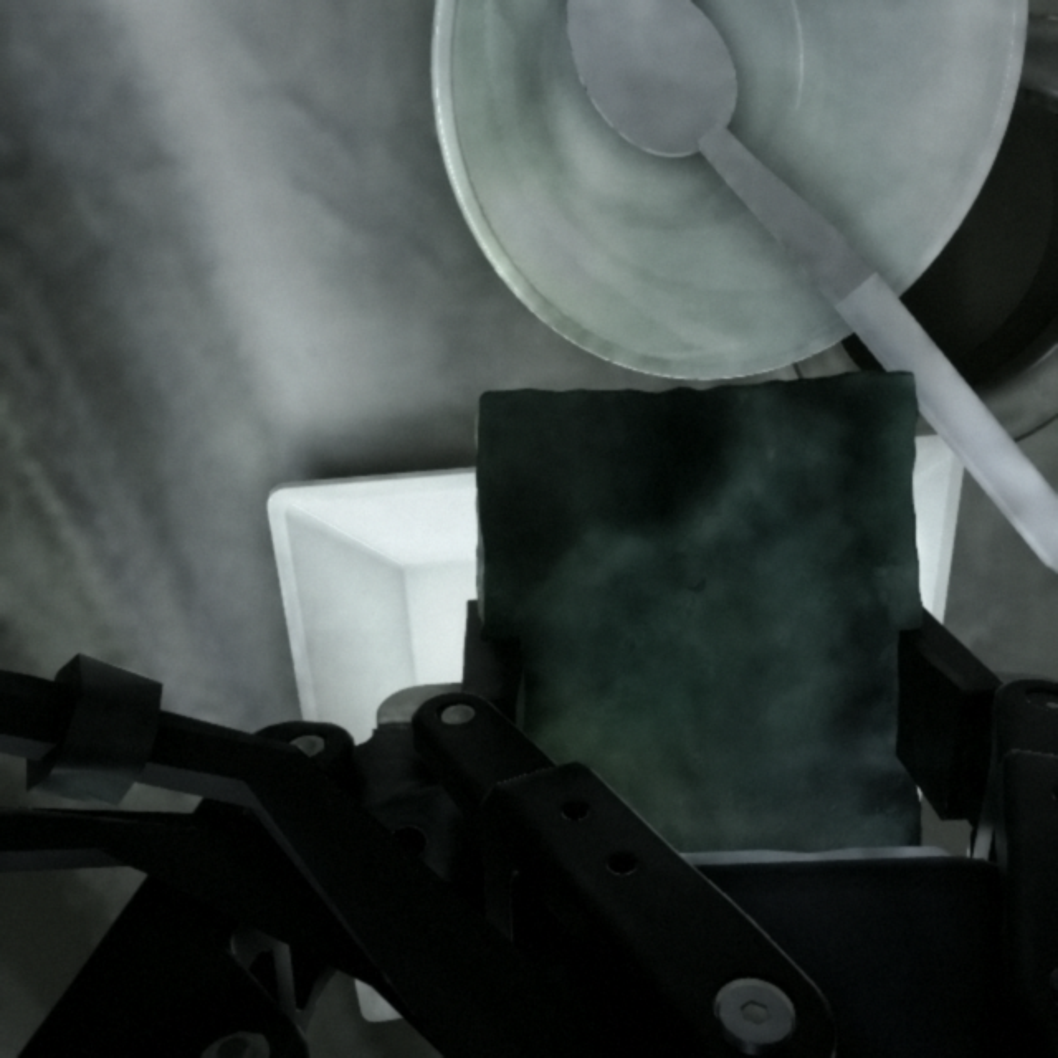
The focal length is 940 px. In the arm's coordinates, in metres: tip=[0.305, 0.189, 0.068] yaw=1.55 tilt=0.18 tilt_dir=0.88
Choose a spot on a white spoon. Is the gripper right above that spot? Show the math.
White spoon: at (681, 85)
Spot straight below the gripper: (585, 474)
Offset right in the image ≈ 0.021 m
Offset up in the image ≈ 0.089 m
Image right, in the arm's axes = (cos(yaw), sin(yaw)) = (cos(1.55), sin(1.55)) = (0.021, 1.000)
Image up, in the arm's axes = (-sin(yaw), cos(yaw)) = (-1.000, 0.021)
Move = offset right × image right + offset up × image up = 0.021 × (0.021, 1.000) + 0.089 × (-1.000, 0.021) = (-0.089, 0.023) m
Target = tip + move = (0.305, 0.189) + (-0.089, 0.023) = (0.216, 0.212) m
Length of the move = √((-0.089)² + 0.023²) = 0.092 m
Lined up (within 0.02 m)? 0.092 ≥ 0.02, so no
